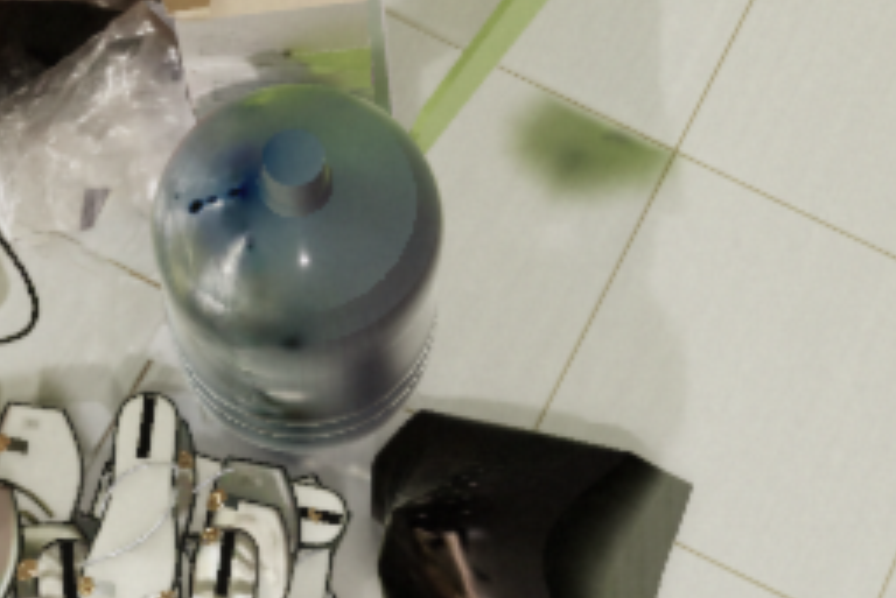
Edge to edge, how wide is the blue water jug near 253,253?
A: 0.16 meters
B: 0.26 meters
B
